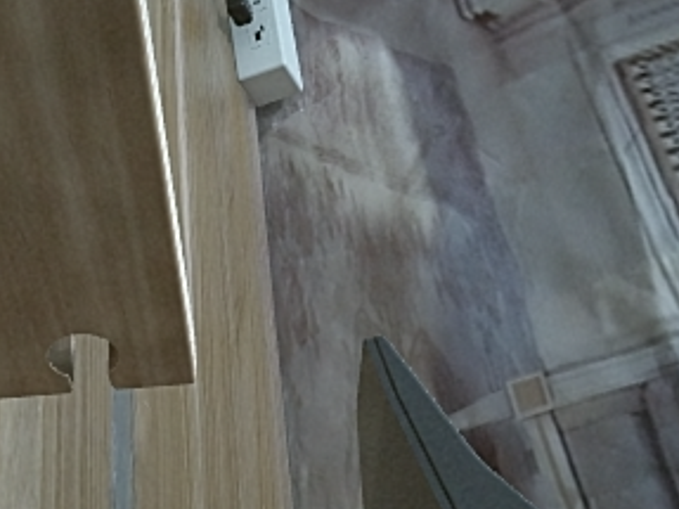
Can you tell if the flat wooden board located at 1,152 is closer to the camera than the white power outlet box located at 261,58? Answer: Yes.
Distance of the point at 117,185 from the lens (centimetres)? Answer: 15.1 centimetres.
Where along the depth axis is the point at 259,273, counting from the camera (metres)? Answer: 0.835 metres.
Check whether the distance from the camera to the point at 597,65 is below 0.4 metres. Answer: No.
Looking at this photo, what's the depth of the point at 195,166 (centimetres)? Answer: 74.7 centimetres.
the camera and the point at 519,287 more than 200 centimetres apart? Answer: No.
